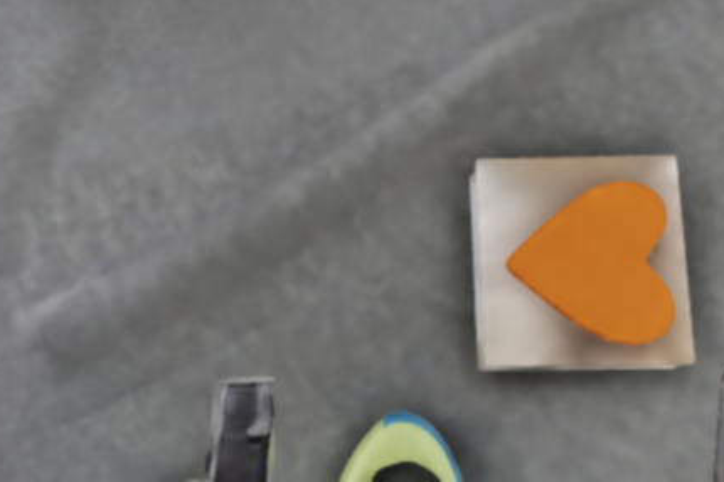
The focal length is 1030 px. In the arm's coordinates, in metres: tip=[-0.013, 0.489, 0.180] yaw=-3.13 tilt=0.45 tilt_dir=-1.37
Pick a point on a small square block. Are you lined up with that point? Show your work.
Small square block: at (586, 302)
Going straight down, the gripper lands at: (450, 421)
Gap right in the image ≈ 0.031 m
Gap up in the image ≈ 0.027 m
Image right, in the arm's axes = (cos(yaw), sin(yaw)) = (cos(-3.13), sin(-3.13)) = (-1.000, -0.012)
Image up, in the arm's axes = (-sin(yaw), cos(yaw)) = (0.012, -1.000)
Move = gap right × image right + gap up × image up = 0.031 × (-1.000, -0.012) + 0.027 × (0.012, -1.000) = (-0.031, -0.027) m
Goal = tip + move = (-0.013, 0.489) + (-0.031, -0.027) = (-0.044, 0.462) m
Length of the move = √((-0.031)² + (-0.027)²) = 0.041 m
Lined up (within 0.02 m)? 0.041 ≥ 0.02, so no
